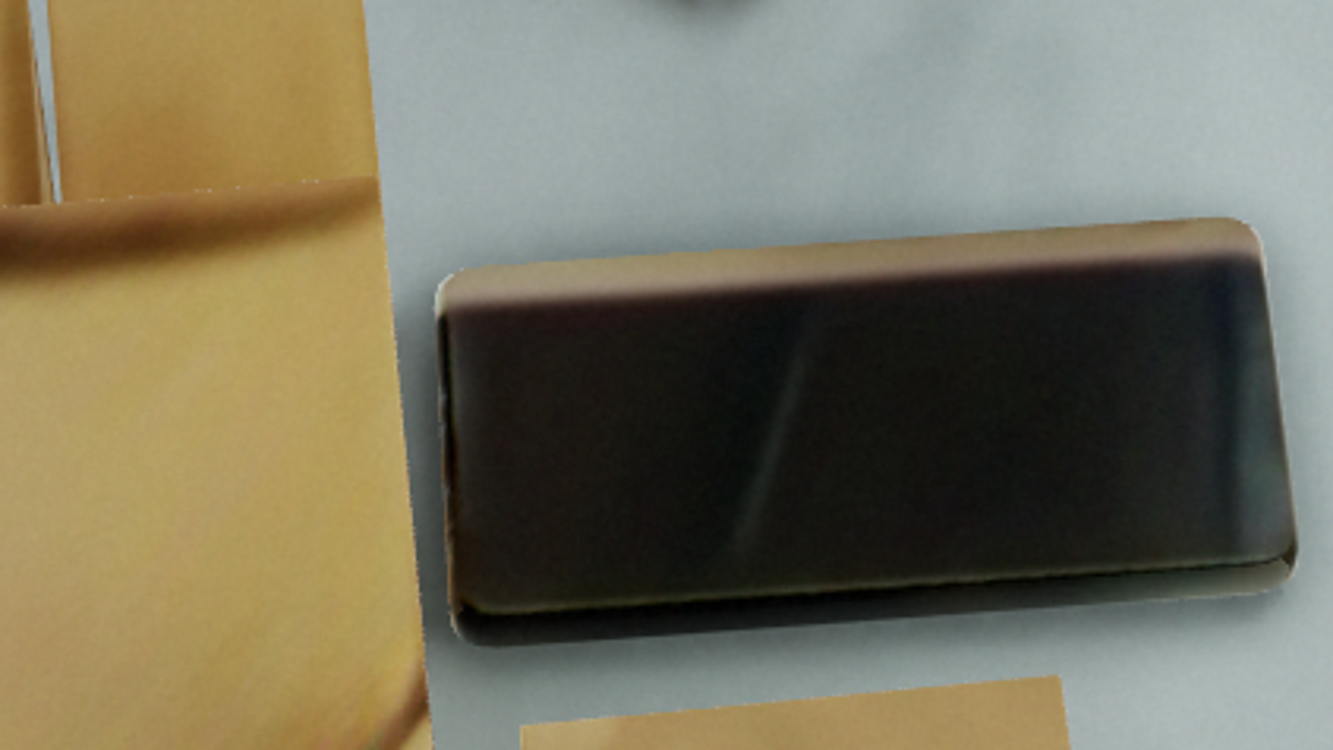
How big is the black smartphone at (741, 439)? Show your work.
Real size ≈ 16.0 cm
Endpoints: (441, 461), (1282, 401)
Size in pixels = √((1282 − 441)² + (461 − 401)²) = 843 px
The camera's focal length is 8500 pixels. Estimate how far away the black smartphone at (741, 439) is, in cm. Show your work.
Distance = focal length × real size / size in pixels = 8500 × 16.0 / 843 = 161.3 cm
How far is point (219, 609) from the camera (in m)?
1.401
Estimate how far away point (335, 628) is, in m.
1.401
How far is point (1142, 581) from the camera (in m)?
1.610
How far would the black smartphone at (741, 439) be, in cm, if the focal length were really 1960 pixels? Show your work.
Distance = focal length × real size / size in pixels = 1960 × 16.0 / 843 = 37.2 cm
